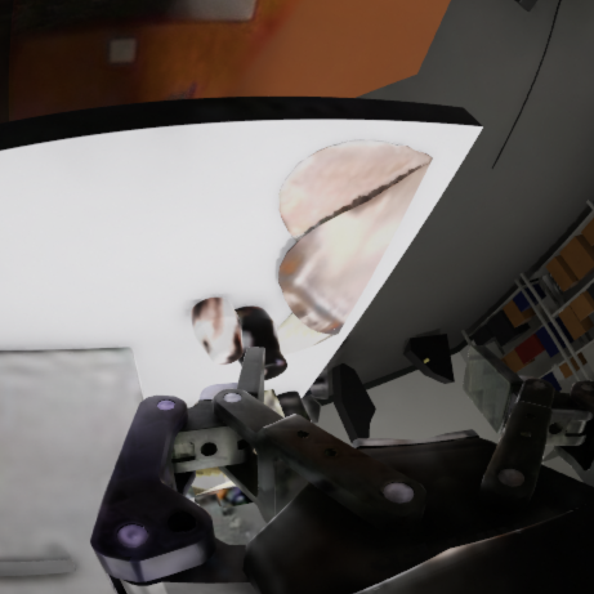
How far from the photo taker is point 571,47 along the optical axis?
3.423ft

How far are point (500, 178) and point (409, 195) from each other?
66.95 inches

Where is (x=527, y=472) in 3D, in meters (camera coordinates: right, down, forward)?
(0.049, 0.039, 0.070)

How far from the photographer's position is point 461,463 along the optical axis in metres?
0.09

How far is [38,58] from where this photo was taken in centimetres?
57.4

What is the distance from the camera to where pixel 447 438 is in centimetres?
9.5

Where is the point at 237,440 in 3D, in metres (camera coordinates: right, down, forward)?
(-0.017, 0.042, 0.109)

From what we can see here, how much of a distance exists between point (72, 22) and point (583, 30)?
167.9 cm

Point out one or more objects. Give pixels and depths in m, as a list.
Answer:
- pink cloth [351,214]: 0.311 m

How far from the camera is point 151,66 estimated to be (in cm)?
70.7

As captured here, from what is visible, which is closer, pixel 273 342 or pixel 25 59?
pixel 273 342

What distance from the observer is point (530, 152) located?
159.0 centimetres

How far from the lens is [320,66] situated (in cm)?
86.3

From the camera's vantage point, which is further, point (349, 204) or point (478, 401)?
point (349, 204)

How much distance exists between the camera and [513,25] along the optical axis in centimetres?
90.4

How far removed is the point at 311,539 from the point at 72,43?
0.88 metres

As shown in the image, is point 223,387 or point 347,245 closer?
point 223,387
